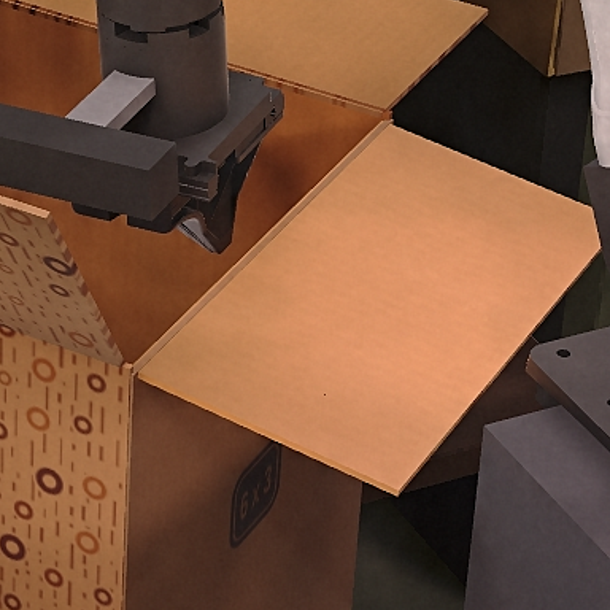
Query: Estimate how far from the lens the surface at (599,353) is.
(1) 6.3 ft
(2) 9.2 ft
(3) 13.3 ft
(4) 4.4 ft
Result: 4
Query: Please give distance of the surface at (599,353) from the surface at (291,378).
(1) 0.7 ft
(2) 1.2 ft
(3) 2.1 ft
(4) 0.4 ft
Result: 4
Query: Work out how far the surface at (572,48) is from the camera's viewpoint.
(1) 4.2 ft
(2) 7.1 ft
Result: 2
Query: Please tell me the depth of the surface at (213,466) as seen from the camera.
(1) 4.7 ft
(2) 8.7 ft
(3) 2.5 ft
Result: 1
Query: How far does the surface at (426,404) lie from the point of view of this shot?
(1) 2.8 ft
(2) 4.4 ft
Result: 2
Query: please estimate depth for the surface at (23,394)
(1) 2.9 ft
(2) 4.4 ft
(3) 6.6 ft
Result: 2
Query: How far would I have to move to get from the surface at (23,394) to the surface at (213,466) in a straight line?
(1) 0.2 ft
(2) 0.4 ft
Result: 2
Query: the depth at the surface at (162,455)?
(1) 1.0 ft
(2) 2.2 ft
(3) 0.5 ft
(4) 4.5 ft
Result: 4
